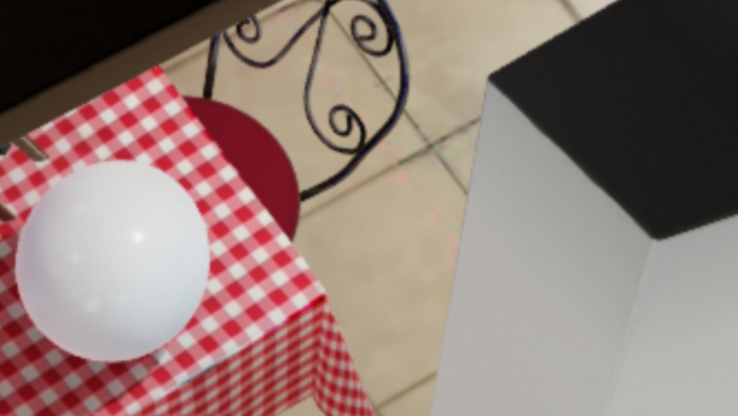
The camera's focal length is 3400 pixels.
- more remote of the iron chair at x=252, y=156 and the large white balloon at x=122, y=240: iron chair
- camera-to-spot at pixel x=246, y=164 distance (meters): 4.3
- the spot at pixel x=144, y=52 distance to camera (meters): 2.1
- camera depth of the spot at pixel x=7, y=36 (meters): 2.1
